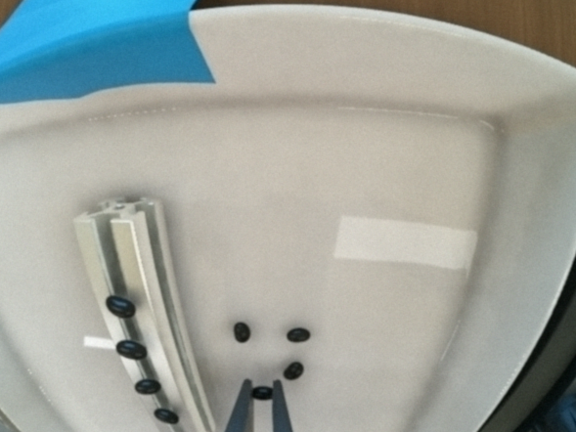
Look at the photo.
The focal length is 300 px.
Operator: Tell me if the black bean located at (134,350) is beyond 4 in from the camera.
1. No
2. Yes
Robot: 1.
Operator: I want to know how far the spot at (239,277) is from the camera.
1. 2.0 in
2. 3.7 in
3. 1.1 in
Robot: 2.
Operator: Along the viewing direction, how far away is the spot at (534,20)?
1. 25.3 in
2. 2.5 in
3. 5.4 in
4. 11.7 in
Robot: 2.
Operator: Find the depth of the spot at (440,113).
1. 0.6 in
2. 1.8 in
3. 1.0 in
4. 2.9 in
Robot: 4.
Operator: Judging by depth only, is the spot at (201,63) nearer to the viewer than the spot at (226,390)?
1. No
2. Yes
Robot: 2.
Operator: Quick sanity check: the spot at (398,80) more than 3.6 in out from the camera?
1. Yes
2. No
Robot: 2.
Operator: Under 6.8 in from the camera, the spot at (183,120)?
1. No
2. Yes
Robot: 2.
